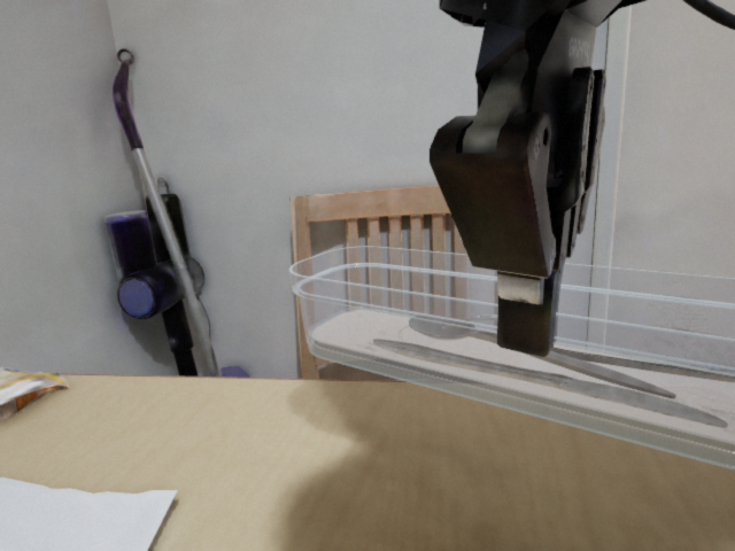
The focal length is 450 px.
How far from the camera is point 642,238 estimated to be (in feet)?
3.442

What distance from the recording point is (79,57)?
2.943 ft

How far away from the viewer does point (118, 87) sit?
91.4 centimetres

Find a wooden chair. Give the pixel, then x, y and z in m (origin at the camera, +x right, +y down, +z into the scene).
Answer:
(391, 200), at (0.050, -0.159, 0.953)

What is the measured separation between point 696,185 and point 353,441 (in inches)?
41.95

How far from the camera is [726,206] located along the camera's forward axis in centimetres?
100.2

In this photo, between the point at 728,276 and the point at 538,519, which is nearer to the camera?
the point at 538,519

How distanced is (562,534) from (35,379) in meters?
0.433

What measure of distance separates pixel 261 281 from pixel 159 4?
0.635 meters

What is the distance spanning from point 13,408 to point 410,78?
32.89 inches

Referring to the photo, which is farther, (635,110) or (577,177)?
(635,110)

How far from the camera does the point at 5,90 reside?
0.744 metres

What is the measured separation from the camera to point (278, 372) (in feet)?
3.766

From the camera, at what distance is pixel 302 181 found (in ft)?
3.301

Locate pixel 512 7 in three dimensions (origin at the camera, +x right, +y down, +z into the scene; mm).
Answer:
(40, -73, 122)

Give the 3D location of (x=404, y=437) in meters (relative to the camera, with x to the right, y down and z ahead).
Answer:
(0.025, 0.110, 0.304)

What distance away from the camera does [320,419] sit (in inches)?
13.05

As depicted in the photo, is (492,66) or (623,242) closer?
(492,66)
